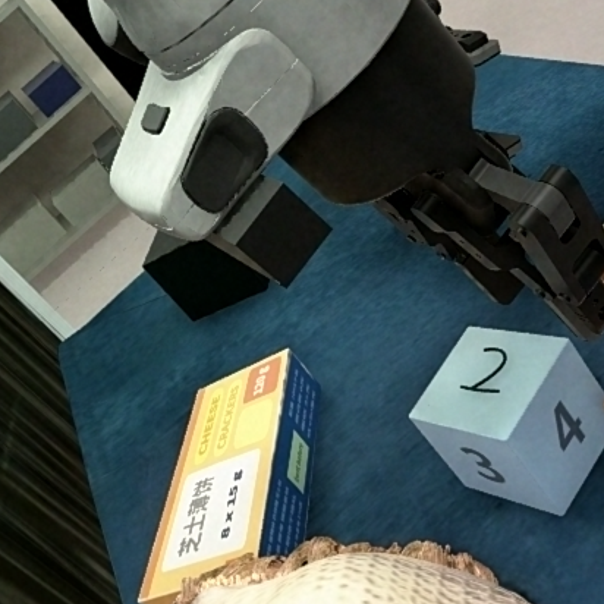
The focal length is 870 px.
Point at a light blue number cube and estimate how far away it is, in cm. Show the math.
Position in the image: (471, 412)
Opposite edges: (441, 367), (596, 460)
Apparent size = √((596 − 441)² + (460 − 367)²) = 181 px
Actual size ≈ 9.7 cm
Depth = focal length × actual size ÷ apparent size = 870 × 9.7 ÷ 181 = 46.6 cm
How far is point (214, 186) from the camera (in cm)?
27.8
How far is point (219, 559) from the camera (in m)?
0.55
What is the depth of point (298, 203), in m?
0.28
